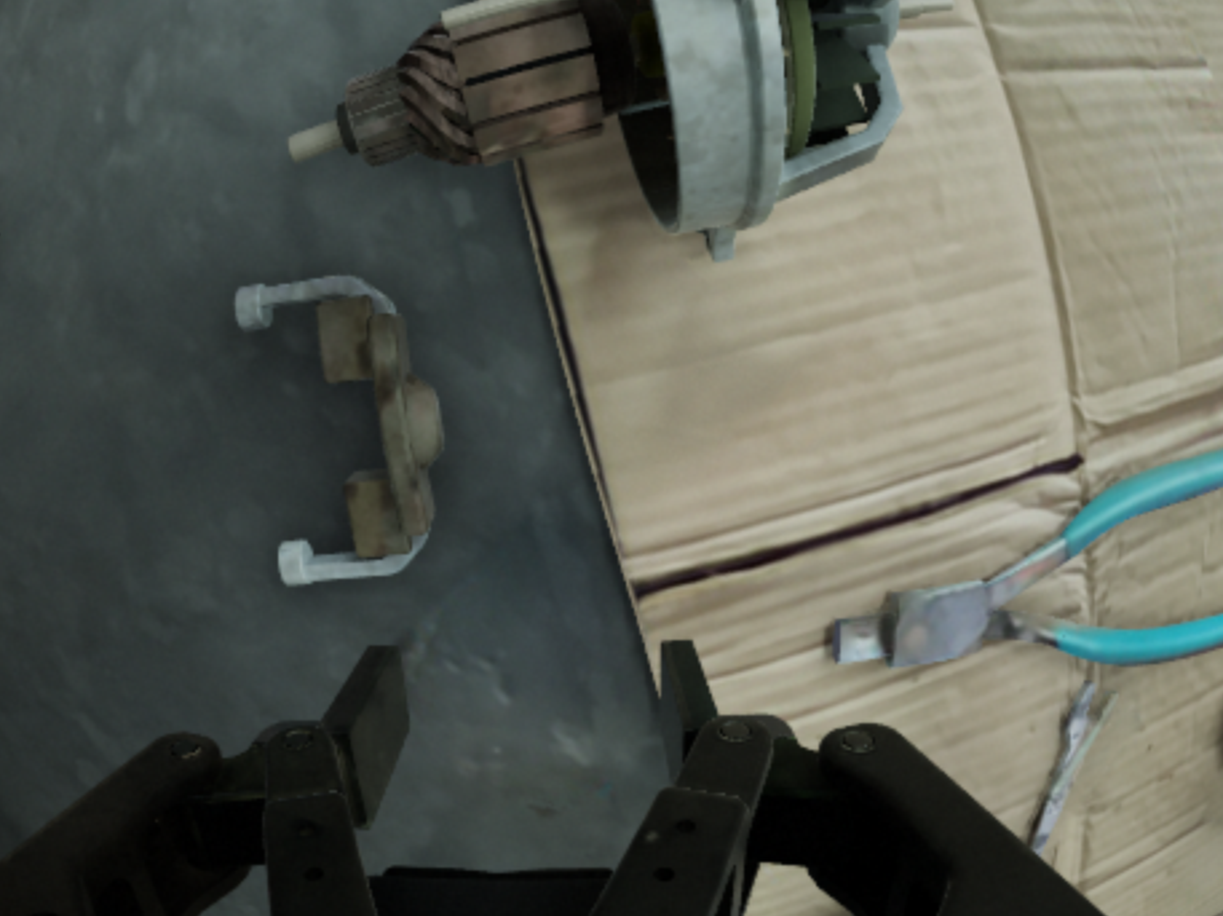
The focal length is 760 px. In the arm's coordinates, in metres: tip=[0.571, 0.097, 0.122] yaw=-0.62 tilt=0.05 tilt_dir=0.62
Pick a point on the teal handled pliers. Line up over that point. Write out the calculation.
Teal handled pliers: pixel (954, 617)
Spot straight below the gripper: (545, 557)
Error right in the picture: about 0.146 m
Error up in the picture: about -0.027 m
Picture right, in the arm's axes = (cos(yaw), sin(yaw)) = (cos(-0.62), sin(-0.62)) = (0.814, -0.581)
Picture up, in the arm's axes = (-sin(yaw), cos(yaw)) = (0.581, 0.814)
Move = error right * picture right + error up * picture up = 0.146 * (0.814, -0.581) + (-0.027) * (0.581, 0.814) = (0.103, -0.107) m
New position = tip + move = (0.571, 0.097) + (0.103, -0.107) = (0.674, -0.010) m
Distance to move = sqrt(0.103^2 + (-0.107)^2) = 0.149 m
Lined up already (within 0.02 m)? 0.149 >= 0.02, so no
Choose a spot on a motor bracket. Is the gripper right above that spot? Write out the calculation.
Motor bracket: pixel (362, 346)
Spot straight below the gripper: (545, 557)
Error right in the picture: about -0.051 m
Error up in the picture: about 0.074 m
Picture right, in the arm's axes = (cos(yaw), sin(yaw)) = (cos(-0.62), sin(-0.62)) = (0.814, -0.581)
Picture up, in the arm's axes = (-sin(yaw), cos(yaw)) = (0.581, 0.814)
Move = error right * picture right + error up * picture up = -0.051 * (0.814, -0.581) + 0.074 * (0.581, 0.814) = (0.001, 0.090) m
New position = tip + move = (0.571, 0.097) + (0.001, 0.090) = (0.572, 0.187) m
Distance to move = sqrt(0.001^2 + 0.090^2) = 0.090 m
Lined up (within 0.02 m)? 0.090 >= 0.02, so no
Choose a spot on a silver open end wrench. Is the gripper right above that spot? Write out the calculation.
Silver open end wrench: pixel (1087, 729)
Spot straight below the gripper: (545, 557)
Error right in the picture: about 0.227 m
Error up in the picture: about -0.091 m
Picture right, in the arm's axes = (cos(yaw), sin(yaw)) = (cos(-0.62), sin(-0.62)) = (0.814, -0.581)
Picture up, in the arm's axes = (-sin(yaw), cos(yaw)) = (0.581, 0.814)
Move = error right * picture right + error up * picture up = 0.227 * (0.814, -0.581) + (-0.091) * (0.581, 0.814) = (0.132, -0.206) m
New position = tip + move = (0.571, 0.097) + (0.132, -0.206) = (0.703, -0.109) m
Distance to move = sqrt(0.132^2 + (-0.206)^2) = 0.245 m
Lined up (within 0.02 m)? 0.245 >= 0.02, so no
